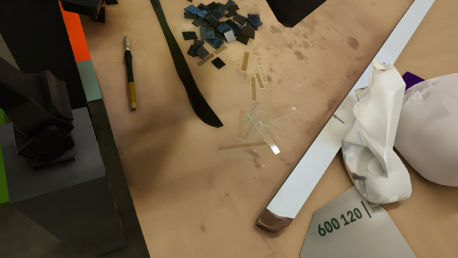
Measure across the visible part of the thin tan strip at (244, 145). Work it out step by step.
Actual span: about 10.0 cm
Endpoints: (217, 148), (266, 143)
Span in pixels = sqrt((266 - 217)^2 + (148 - 143)^2) = 49 px
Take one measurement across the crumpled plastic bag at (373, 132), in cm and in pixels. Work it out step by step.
Actual span: about 25.0 cm
Endpoints: (370, 70), (378, 203)
Span in pixels = sqrt((378 - 370)^2 + (203 - 70)^2) = 133 px
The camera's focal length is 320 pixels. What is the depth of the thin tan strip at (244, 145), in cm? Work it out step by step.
Distance from the camera = focal length * actual span / span in pixels = 320 * 10.0 / 49 = 65.3 cm
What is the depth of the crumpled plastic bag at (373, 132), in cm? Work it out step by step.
Distance from the camera = focal length * actual span / span in pixels = 320 * 25.0 / 133 = 60.2 cm
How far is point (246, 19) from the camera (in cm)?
78.4
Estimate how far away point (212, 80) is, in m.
0.68
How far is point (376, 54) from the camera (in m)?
0.80
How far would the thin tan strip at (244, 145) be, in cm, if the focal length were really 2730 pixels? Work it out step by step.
Distance from the camera = focal length * actual span / span in pixels = 2730 * 10.0 / 49 = 557.1 cm
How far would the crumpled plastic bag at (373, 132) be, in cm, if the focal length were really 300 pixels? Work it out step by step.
Distance from the camera = focal length * actual span / span in pixels = 300 * 25.0 / 133 = 56.4 cm
